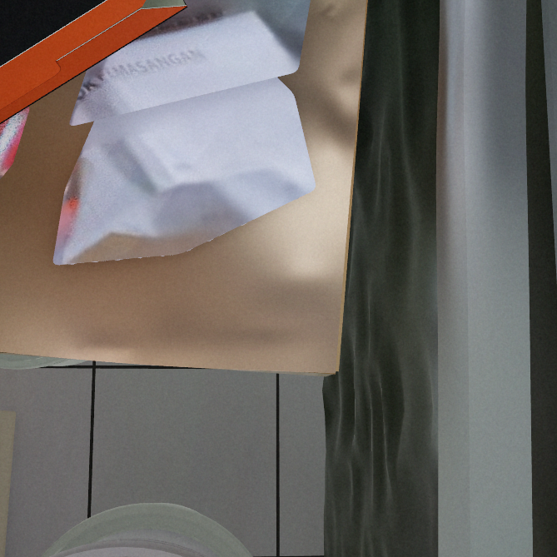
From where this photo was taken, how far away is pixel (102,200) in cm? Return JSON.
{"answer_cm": 50.1}
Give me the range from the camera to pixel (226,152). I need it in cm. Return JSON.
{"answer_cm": 50.2}
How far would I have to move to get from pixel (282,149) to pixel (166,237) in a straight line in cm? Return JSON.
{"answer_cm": 8.5}
